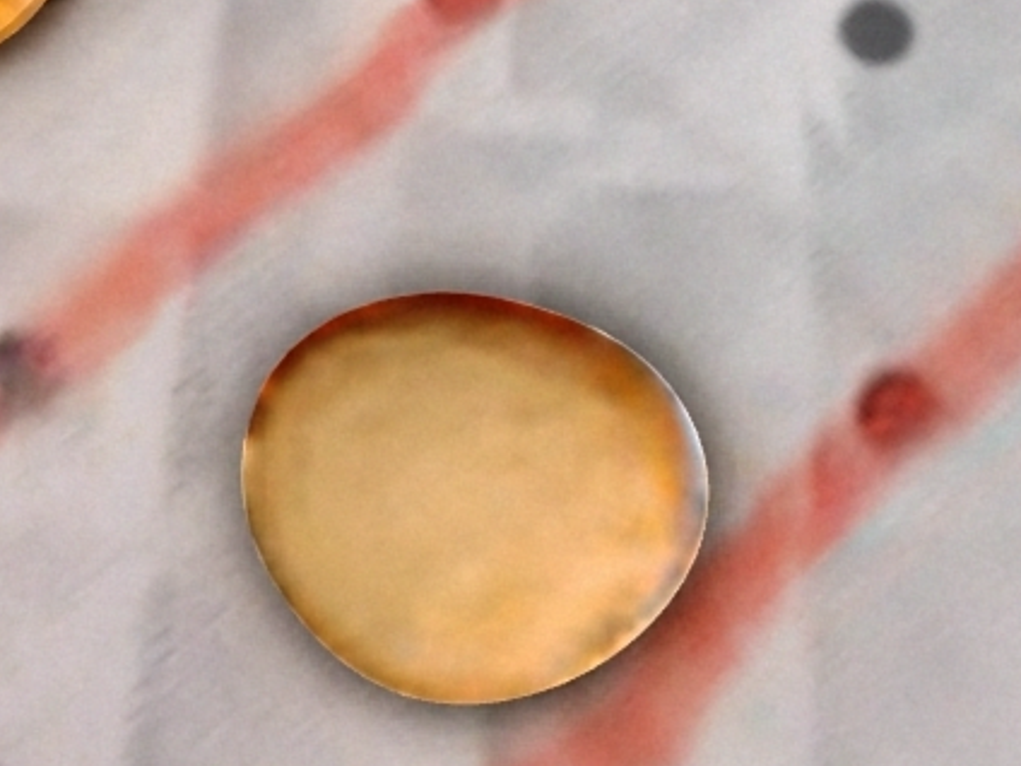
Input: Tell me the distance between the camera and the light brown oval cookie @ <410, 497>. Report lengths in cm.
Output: 8.6 cm
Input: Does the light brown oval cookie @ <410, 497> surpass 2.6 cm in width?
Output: Yes
